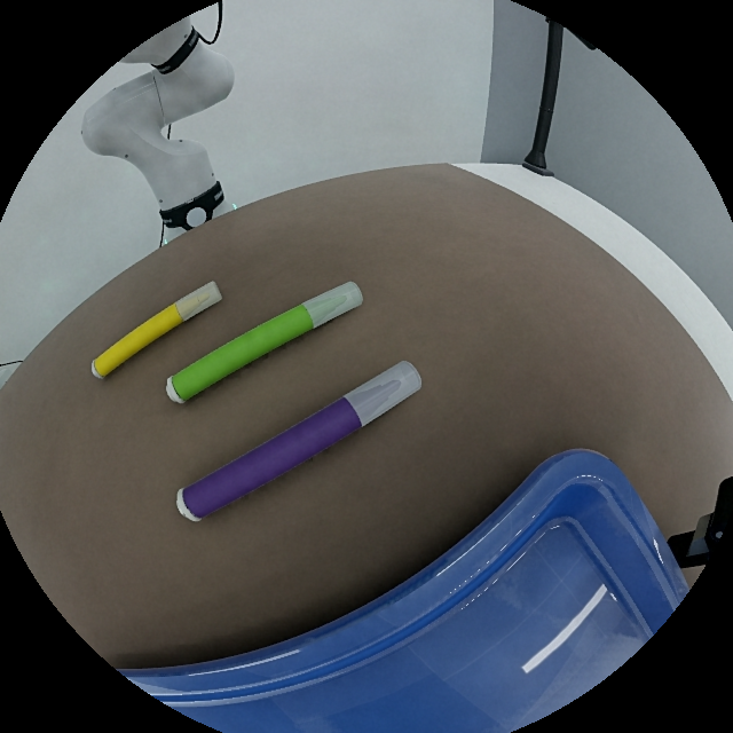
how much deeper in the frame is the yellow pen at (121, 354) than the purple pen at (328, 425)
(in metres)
0.036 metres
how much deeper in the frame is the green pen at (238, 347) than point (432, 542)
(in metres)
0.041 metres
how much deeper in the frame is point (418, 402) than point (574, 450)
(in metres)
0.047 metres
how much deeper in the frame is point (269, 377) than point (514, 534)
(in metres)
0.074 metres
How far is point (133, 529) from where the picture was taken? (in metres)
0.091 metres
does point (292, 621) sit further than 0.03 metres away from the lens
yes
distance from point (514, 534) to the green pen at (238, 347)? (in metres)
0.152 metres
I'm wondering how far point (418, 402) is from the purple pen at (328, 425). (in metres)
0.048 metres
